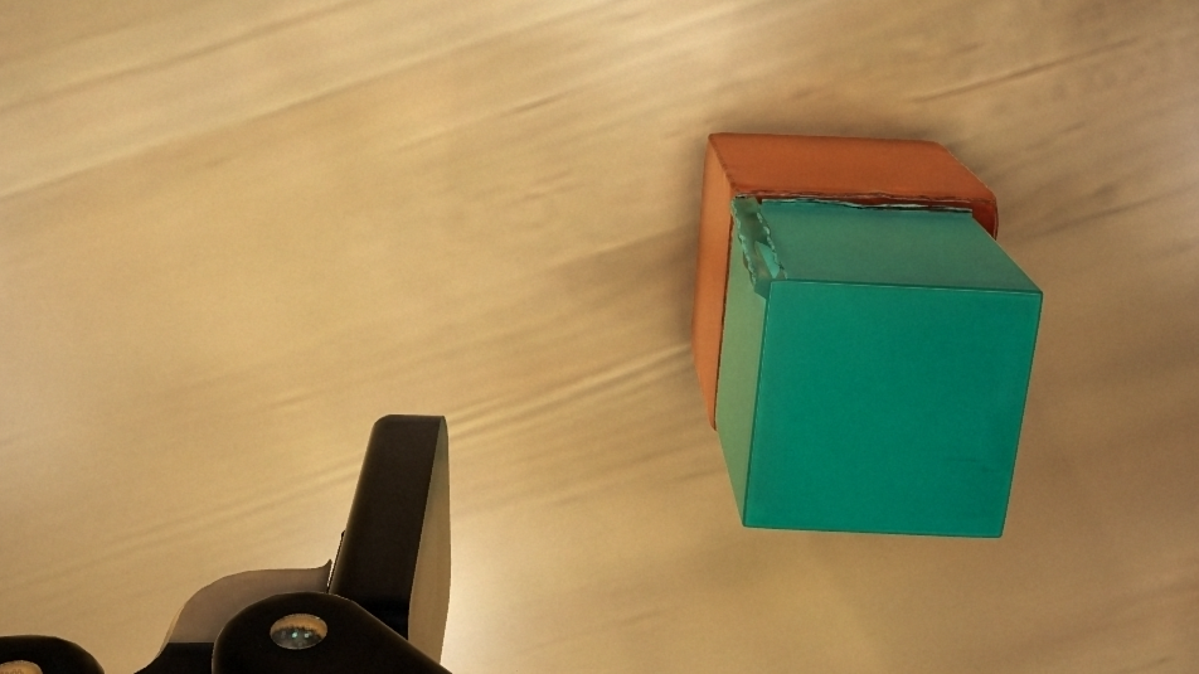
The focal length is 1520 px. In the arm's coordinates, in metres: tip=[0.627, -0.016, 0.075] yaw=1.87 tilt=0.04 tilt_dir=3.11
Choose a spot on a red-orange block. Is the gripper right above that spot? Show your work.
Red-orange block: pixel (792, 165)
Spot straight below the gripper: (693, 117)
Gap right in the picture: about 0.017 m
Gap up in the picture: about -0.002 m
Picture right, in the arm's axes = (cos(yaw), sin(yaw)) = (cos(1.87), sin(1.87)) = (-0.295, 0.956)
Picture up, in the arm's axes = (-sin(yaw), cos(yaw)) = (-0.956, -0.295)
Move = gap right * picture right + gap up * picture up = 0.017 * (-0.295, 0.956) + (-0.002) * (-0.956, -0.295) = (-0.003, 0.017) m
Goal = tip + move = (0.627, -0.016) + (-0.003, 0.017) = (0.624, 0.001) m
Length of the move = sqrt((-0.003)^2 + 0.017^2) = 0.017 m
Lined up (within 0.02 m)? 0.017 < 0.02, so yes
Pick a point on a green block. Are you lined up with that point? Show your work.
Green block: pixel (809, 420)
Spot straight below the gripper: (693, 117)
Gap right in the picture: about 0.012 m
Gap up in the picture: about -0.030 m
Picture right, in the arm's axes = (cos(yaw), sin(yaw)) = (cos(1.87), sin(1.87)) = (-0.295, 0.956)
Picture up, in the arm's axes = (-sin(yaw), cos(yaw)) = (-0.956, -0.295)
Move = gap right * picture right + gap up * picture up = 0.012 * (-0.295, 0.956) + (-0.030) * (-0.956, -0.295) = (0.025, 0.020) m
Goal = tip + move = (0.627, -0.016) + (0.025, 0.020) = (0.652, 0.004) m
Length of the move = sqrt(0.025^2 + 0.020^2) = 0.032 m
Lined up (within 0.02 m)? 0.032 >= 0.02, so no
